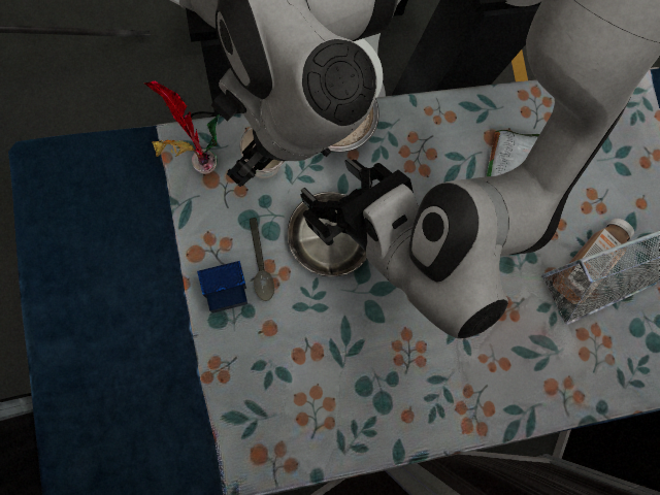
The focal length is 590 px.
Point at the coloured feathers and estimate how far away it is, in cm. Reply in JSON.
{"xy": [204, 162], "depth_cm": 92.2}
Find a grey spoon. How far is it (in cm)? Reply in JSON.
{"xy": [264, 294], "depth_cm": 92.1}
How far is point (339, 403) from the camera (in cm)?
91.1
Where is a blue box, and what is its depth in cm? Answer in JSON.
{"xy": [224, 277], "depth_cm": 86.1}
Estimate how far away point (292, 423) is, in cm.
89.7
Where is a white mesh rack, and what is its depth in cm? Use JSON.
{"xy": [625, 244], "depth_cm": 88.1}
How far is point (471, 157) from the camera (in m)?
1.005
